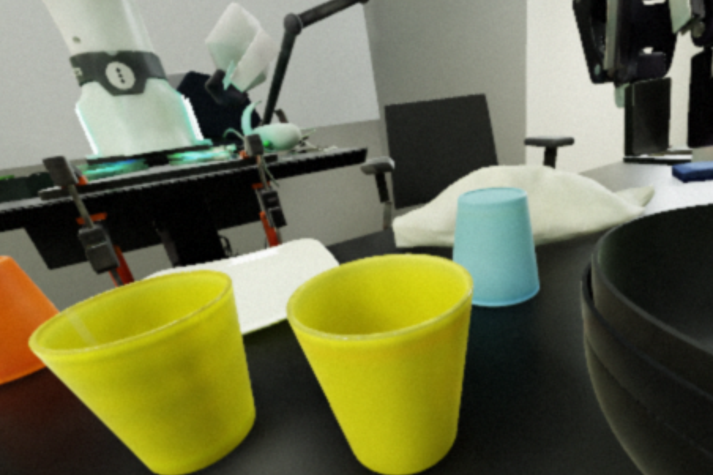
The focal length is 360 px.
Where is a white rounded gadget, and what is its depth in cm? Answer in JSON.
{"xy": [272, 139], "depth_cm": 65.9}
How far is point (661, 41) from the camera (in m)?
0.180
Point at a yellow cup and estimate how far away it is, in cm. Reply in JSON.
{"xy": [379, 314], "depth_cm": 19.4}
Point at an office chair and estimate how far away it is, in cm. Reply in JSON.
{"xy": [458, 142], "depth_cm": 147.2}
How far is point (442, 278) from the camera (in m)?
0.175
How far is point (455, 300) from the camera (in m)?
0.169
